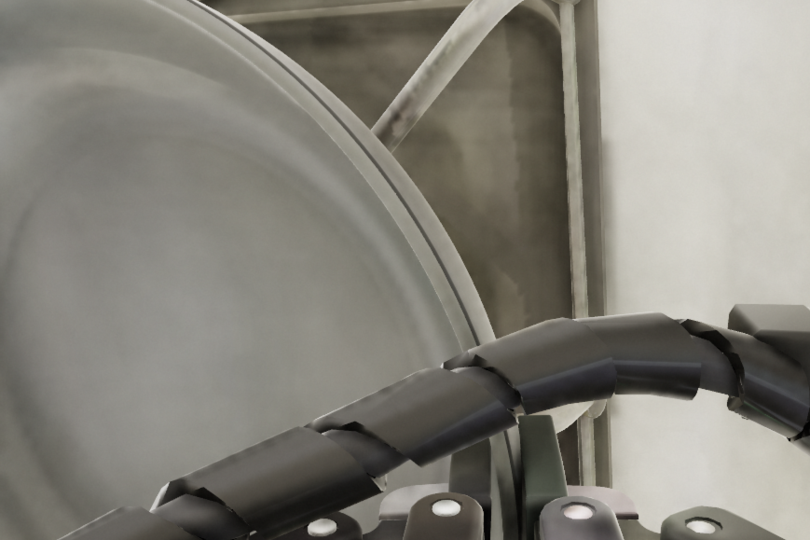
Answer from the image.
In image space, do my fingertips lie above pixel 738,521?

yes

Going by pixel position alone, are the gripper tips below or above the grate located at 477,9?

below

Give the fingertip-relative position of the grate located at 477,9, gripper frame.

0.5 cm left / 8.6 cm up / 3.6 cm forward

